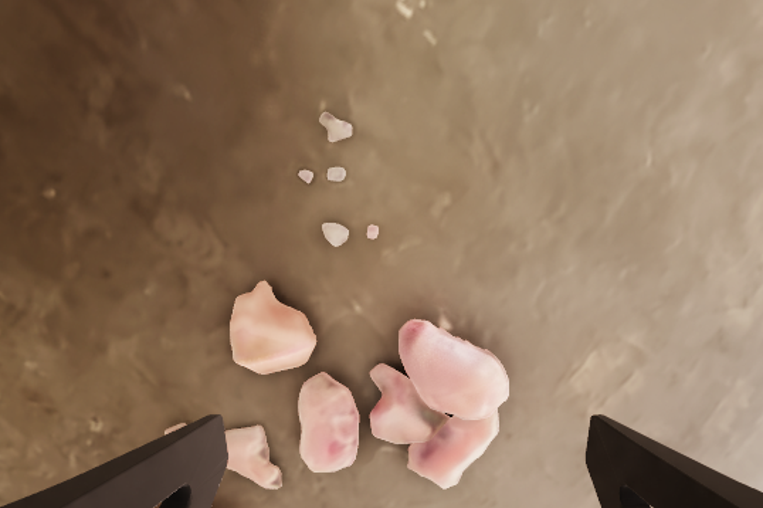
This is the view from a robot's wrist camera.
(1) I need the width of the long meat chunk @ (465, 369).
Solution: around 1.4 inches
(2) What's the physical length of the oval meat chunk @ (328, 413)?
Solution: around 2.0 inches
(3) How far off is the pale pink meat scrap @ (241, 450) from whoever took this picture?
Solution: around 8.0 inches
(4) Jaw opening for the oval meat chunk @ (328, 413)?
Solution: around 1.2 inches
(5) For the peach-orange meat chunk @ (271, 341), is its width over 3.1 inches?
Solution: no
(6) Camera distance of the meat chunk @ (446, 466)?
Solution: around 7.8 inches
